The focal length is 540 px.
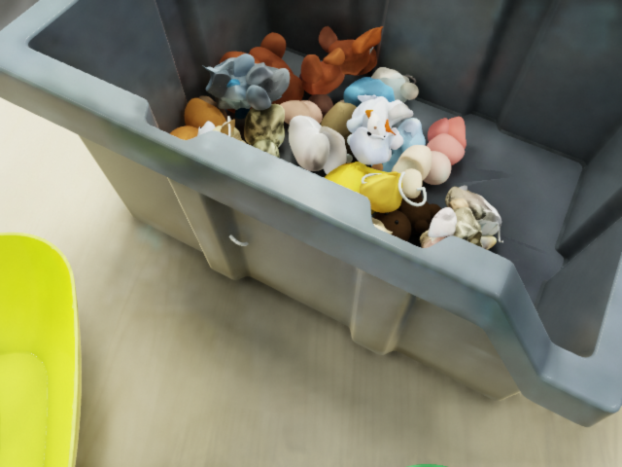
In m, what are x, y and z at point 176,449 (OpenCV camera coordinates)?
(-0.085, 0.136, 0.341)

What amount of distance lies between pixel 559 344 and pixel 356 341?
0.131m

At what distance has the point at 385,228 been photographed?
14.42 inches

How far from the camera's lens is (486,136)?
0.461 meters

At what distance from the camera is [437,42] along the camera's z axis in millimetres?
430

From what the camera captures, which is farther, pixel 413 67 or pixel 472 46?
pixel 413 67

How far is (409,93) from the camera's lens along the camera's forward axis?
17.85 inches

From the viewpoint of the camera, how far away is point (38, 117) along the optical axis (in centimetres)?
48.2

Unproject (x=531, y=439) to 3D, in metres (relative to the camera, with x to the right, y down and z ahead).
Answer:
(0.142, 0.133, 0.348)

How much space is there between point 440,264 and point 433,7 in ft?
0.883

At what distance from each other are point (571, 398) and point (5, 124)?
0.485 meters

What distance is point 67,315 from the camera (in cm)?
34.1

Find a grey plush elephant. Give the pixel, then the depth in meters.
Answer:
(229, 92), 0.410 meters

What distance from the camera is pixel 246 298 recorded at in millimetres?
395

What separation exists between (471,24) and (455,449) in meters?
0.303

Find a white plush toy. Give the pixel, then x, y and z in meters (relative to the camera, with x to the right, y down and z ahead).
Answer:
[306,148], at (-0.003, -0.066, 0.415)

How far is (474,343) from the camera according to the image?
29.9cm

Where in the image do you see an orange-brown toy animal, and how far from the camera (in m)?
(356, 59), 0.441 m

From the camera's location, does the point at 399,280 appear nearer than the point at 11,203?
Yes

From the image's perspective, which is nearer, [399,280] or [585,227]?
[399,280]
